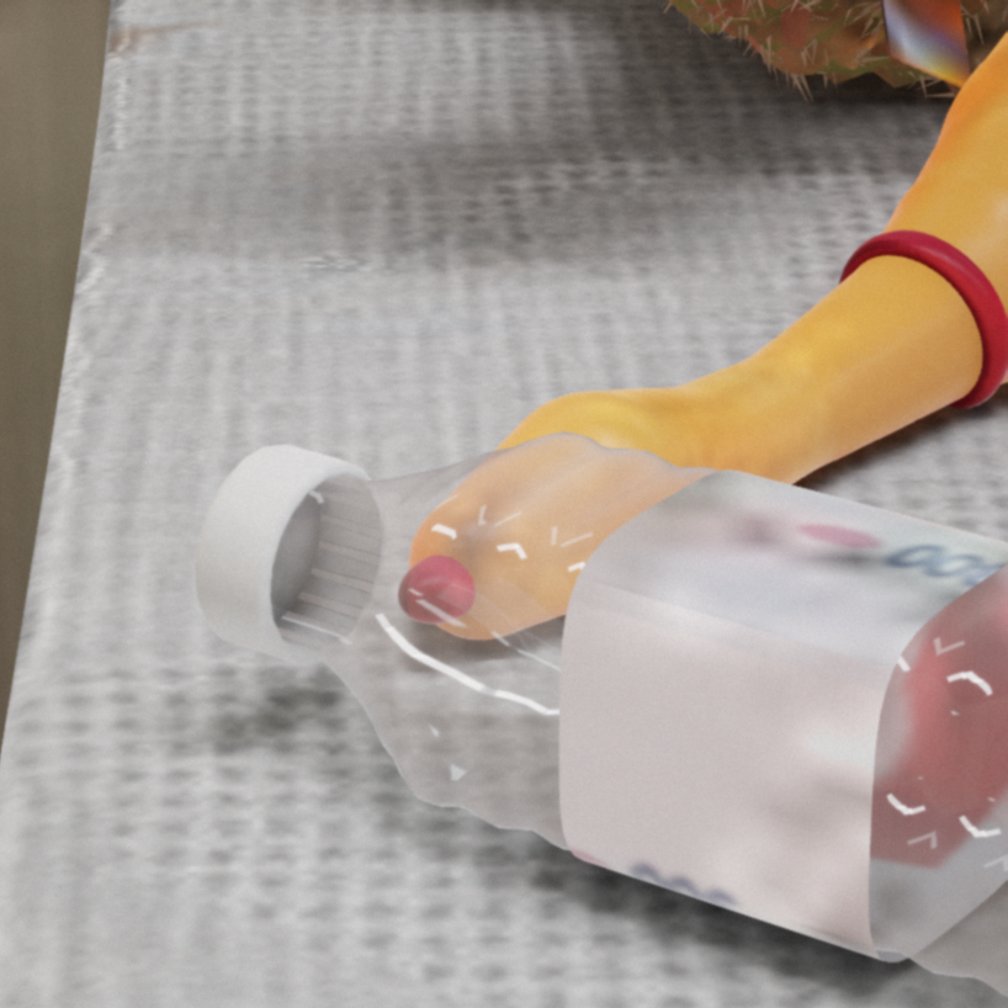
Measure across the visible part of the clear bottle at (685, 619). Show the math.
Physical size ~ 5.6 cm
Edges: (614, 871), (729, 469)
Apparent size = sqrt((729 - 614)**2 + (871 - 469)**2) = 418 px
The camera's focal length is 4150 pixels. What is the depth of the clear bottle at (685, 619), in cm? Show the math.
Distance = focal length * physical size / apparent size = 4150 * 5.6 / 418 = 55.6 cm
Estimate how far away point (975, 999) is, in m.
0.531
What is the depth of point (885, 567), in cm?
53.1
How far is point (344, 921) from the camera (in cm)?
55.2
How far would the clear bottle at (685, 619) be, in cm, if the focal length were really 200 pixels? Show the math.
Distance = focal length * physical size / apparent size = 200 * 5.6 / 418 = 2.7 cm
